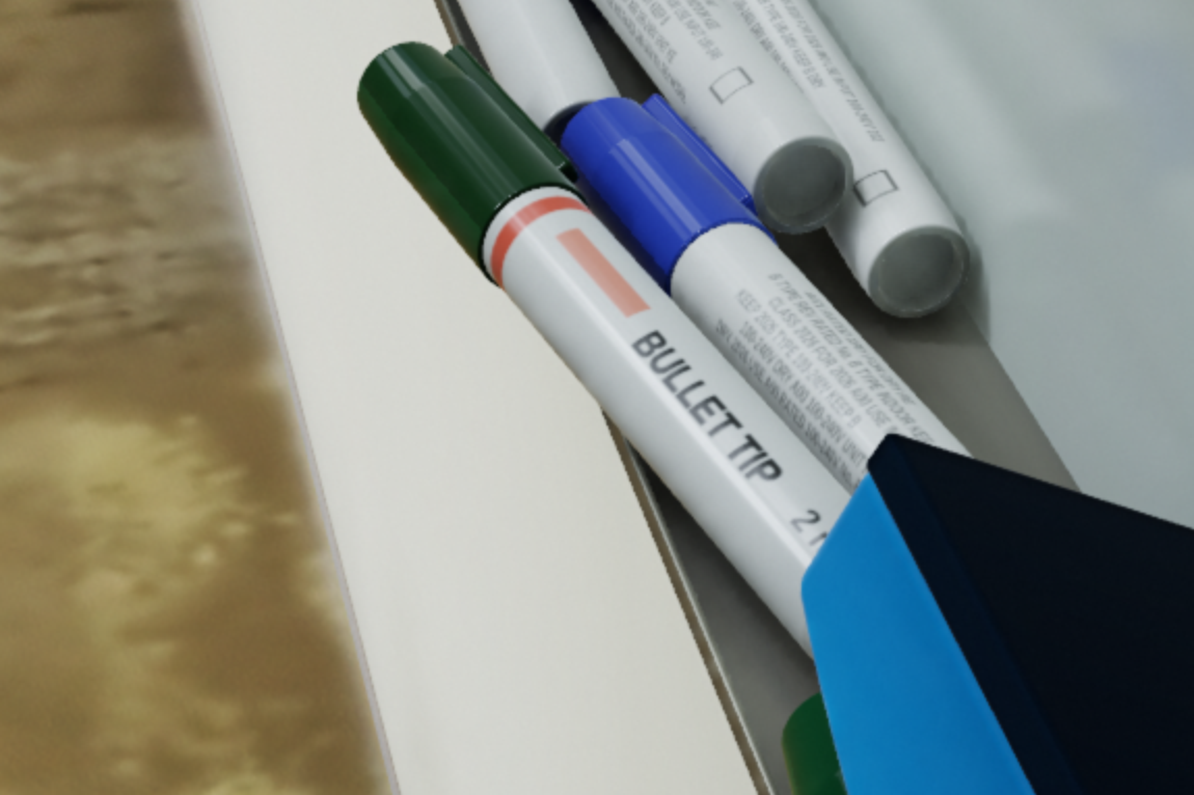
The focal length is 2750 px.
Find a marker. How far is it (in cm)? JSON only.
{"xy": [742, 501], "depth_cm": 33.2}
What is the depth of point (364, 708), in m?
1.559
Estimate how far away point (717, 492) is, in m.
0.336
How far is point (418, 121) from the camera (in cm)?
39.7
